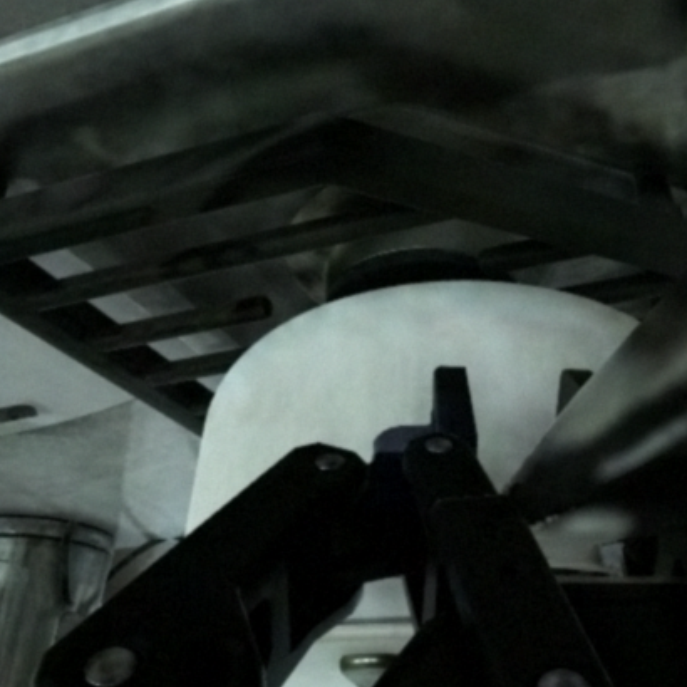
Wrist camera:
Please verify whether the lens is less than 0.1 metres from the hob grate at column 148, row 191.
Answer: no
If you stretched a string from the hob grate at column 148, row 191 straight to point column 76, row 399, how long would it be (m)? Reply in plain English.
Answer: A straight line from the hob grate at column 148, row 191 to point column 76, row 399 would be 0.257 metres long.
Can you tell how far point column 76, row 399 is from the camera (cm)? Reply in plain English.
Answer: The distance from the camera to point column 76, row 399 is 44.6 centimetres.
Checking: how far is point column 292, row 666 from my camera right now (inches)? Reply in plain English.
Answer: The camera is separated from point column 292, row 666 by 4.5 inches.
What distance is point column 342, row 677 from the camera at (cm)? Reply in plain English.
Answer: Point column 342, row 677 appears at a camera distance of 24.4 centimetres.
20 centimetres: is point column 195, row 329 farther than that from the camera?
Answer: yes
